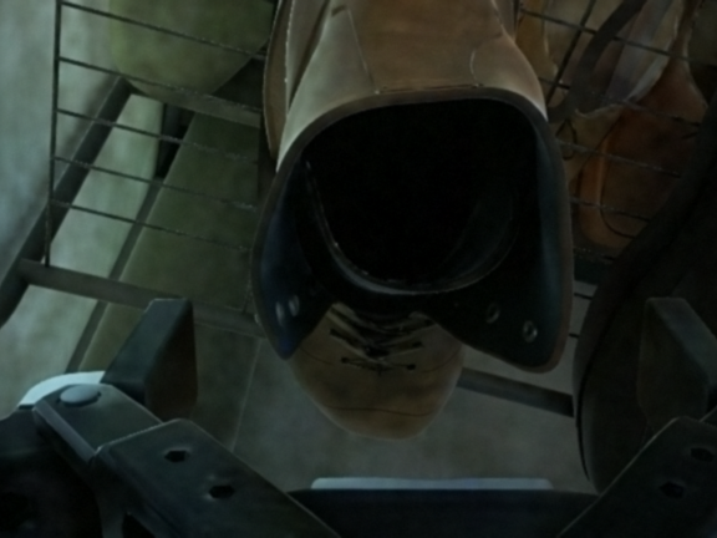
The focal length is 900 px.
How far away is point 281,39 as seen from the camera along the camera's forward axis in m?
0.329

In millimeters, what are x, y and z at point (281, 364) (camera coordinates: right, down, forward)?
(-70, 88, 827)

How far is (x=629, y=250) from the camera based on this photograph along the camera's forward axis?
0.428m

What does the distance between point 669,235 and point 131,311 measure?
415mm

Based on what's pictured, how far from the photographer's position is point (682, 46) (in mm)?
502

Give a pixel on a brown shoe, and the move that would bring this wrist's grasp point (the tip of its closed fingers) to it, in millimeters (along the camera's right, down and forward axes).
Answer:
(431, 245), offset (21, -21, 216)

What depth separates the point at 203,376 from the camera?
0.640m

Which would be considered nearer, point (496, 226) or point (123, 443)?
point (123, 443)

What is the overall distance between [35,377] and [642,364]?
578mm

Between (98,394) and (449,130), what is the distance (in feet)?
0.825

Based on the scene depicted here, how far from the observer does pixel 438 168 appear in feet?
1.222

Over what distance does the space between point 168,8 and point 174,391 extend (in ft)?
1.369

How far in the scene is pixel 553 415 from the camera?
85.7 centimetres

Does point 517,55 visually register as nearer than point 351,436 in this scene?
Yes

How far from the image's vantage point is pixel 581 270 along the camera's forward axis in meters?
1.027

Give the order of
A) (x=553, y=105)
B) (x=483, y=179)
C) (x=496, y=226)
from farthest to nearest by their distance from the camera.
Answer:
1. (x=553, y=105)
2. (x=483, y=179)
3. (x=496, y=226)

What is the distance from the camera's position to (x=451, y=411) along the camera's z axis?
0.831 m

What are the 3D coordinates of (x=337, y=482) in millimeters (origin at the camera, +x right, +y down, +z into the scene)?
(-2, 26, 109)
